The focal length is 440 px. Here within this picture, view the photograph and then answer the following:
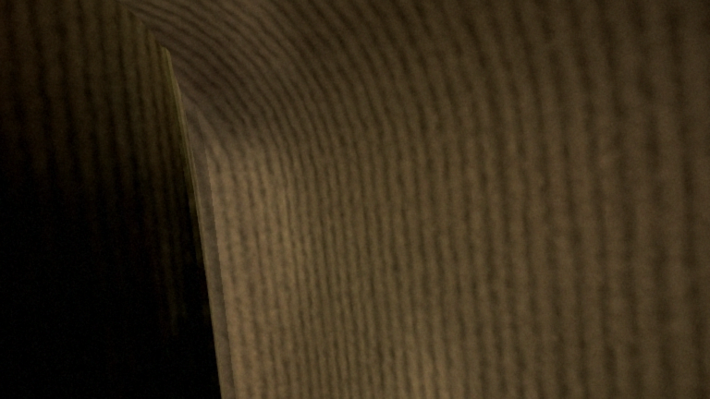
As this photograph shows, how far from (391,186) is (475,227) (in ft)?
0.09

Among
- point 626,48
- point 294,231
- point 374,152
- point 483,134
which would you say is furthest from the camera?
point 294,231

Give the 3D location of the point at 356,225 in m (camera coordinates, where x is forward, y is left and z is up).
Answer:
(0.135, 0.000, -0.008)

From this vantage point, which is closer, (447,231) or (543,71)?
(543,71)

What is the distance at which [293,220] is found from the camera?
0.503ft

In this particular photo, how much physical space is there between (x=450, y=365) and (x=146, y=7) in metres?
0.13

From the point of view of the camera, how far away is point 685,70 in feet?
0.25

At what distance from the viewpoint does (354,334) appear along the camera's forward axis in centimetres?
14.0

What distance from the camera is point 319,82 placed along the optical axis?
0.13 m

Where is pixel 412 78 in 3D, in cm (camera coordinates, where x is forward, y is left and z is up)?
(10.9, -1.4, 3.0)

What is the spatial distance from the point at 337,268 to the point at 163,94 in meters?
0.08

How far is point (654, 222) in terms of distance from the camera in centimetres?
8.2

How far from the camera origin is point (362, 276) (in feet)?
0.44

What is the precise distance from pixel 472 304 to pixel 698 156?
5.7cm

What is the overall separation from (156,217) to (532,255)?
101 mm

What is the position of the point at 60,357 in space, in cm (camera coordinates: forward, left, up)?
(10.2, 6.9, -3.7)

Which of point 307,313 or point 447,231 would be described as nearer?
point 447,231

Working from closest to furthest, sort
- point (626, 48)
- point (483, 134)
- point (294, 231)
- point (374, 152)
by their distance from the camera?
point (626, 48) → point (483, 134) → point (374, 152) → point (294, 231)

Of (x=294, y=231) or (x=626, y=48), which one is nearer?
(x=626, y=48)

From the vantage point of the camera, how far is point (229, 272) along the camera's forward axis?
0.17 m

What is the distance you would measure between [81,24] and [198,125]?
5.4 cm

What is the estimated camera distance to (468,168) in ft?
0.35

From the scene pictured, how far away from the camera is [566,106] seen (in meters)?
0.09
